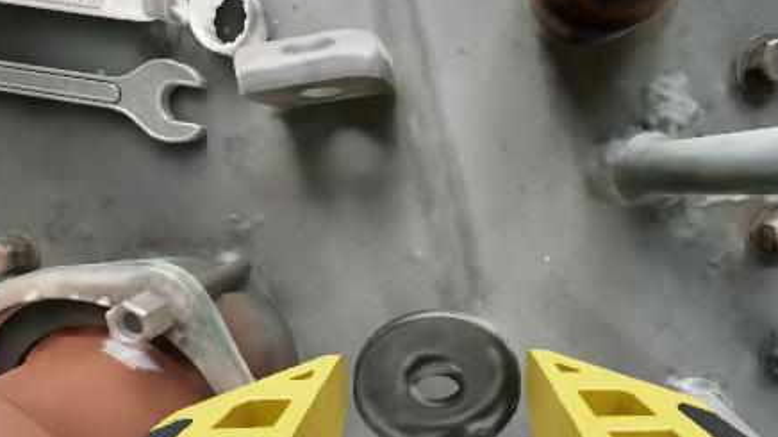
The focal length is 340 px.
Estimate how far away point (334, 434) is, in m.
0.08
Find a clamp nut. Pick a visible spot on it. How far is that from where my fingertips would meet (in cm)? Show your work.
Where the fingertips would meet: pixel (436, 365), depth ~ 9.1 cm
Clamp nut: pixel (150, 314), depth ~ 10.6 cm
Forward = object depth - fingertip depth = 10.6 - 9.1 = 1.5 cm
Right of the fingertips ~ -9.0 cm
Down from the fingertips ~ -0.9 cm
Distance = sqrt(forward**2 + right**2 + down**2) = sqrt(1.5**2 + (-9.0)**2 + (-0.9)**2) = 9.2 cm
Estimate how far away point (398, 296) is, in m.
0.16
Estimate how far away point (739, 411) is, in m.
0.16
